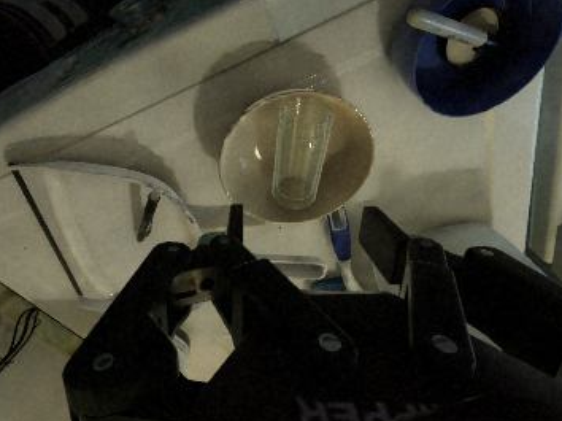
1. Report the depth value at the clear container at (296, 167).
10.8 in from the camera.
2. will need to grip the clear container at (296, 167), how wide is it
I'd estimate 1.6 in.
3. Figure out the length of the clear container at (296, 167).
I'd guess 4.2 in.
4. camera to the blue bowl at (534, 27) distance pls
I'd estimate 9.7 in.
